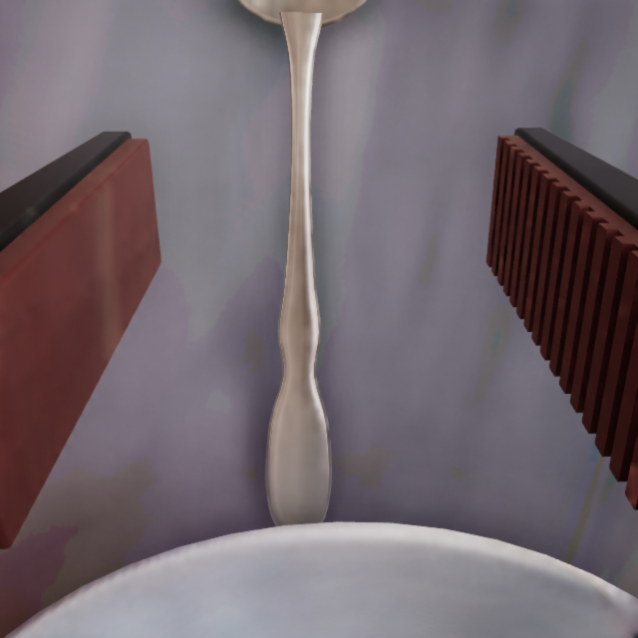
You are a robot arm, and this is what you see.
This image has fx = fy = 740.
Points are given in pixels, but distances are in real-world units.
* **distance from point [68, 599] to point [560, 630]:** 0.104 m.
* **closest to lens, point [383, 609] or point [581, 153]:** Point [581, 153].
* **distance from point [383, 609] to point [49, 243]:** 0.123 m.
